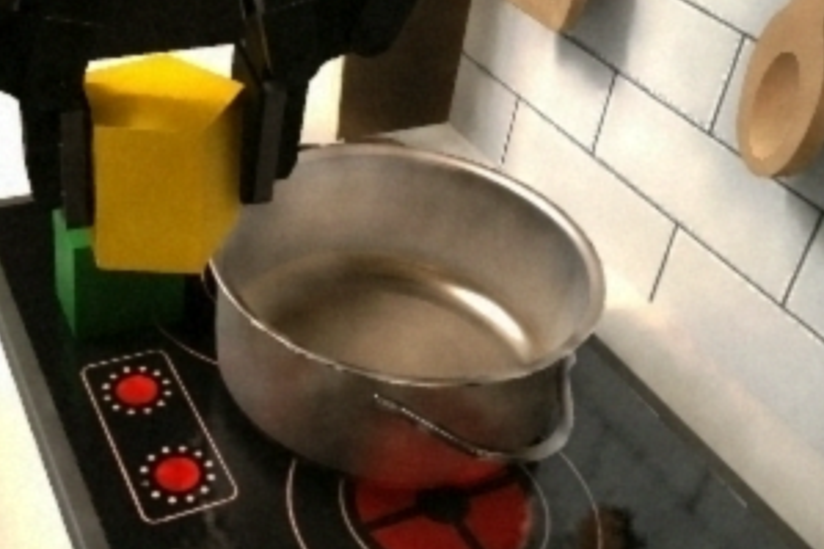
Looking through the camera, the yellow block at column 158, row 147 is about 0.237 meters away.
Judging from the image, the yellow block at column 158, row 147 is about 0.054 meters long.
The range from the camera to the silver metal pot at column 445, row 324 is 0.376 meters.
